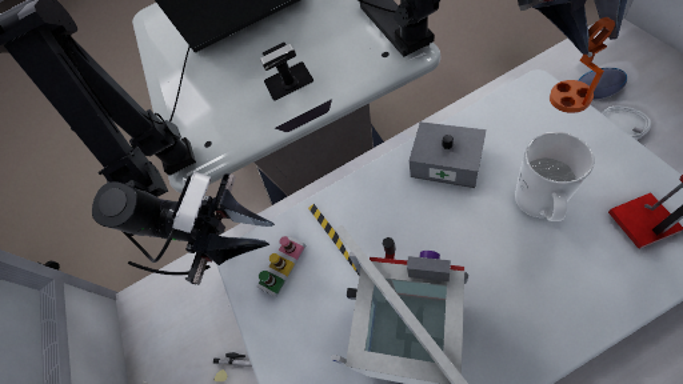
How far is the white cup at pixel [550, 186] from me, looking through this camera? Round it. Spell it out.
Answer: Twenty inches.
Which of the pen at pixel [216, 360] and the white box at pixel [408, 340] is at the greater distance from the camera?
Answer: The pen.
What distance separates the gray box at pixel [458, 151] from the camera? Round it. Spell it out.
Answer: Twenty-five inches.
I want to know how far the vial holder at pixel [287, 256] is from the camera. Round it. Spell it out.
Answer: Twenty-six inches.
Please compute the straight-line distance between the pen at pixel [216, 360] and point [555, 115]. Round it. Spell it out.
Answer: Twenty-nine inches.
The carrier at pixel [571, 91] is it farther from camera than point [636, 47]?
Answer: No.
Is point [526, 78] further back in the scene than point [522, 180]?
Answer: Yes.
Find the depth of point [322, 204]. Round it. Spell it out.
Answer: Twenty-eight inches.
